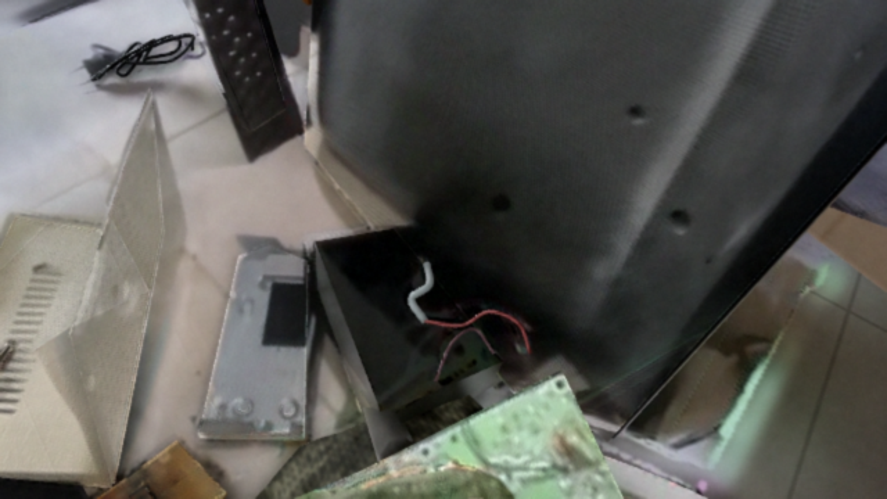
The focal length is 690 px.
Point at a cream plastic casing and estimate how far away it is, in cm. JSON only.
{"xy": [63, 309], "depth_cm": 58.2}
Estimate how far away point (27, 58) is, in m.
0.772
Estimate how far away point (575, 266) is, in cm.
44.8
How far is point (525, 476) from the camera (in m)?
0.348
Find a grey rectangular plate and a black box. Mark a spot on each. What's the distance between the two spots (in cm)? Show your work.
Grey rectangular plate: pixel (257, 311), depth: about 59.9 cm
Black box: pixel (401, 327), depth: about 54.6 cm
Gap across the image: about 12.9 cm
Depth gap = 59.9 - 54.6 = 5.3 cm
Distance = sqrt(gap across the image^2 + depth gap^2) = sqrt(12.9^2 + 5.3^2) = 13.9 cm
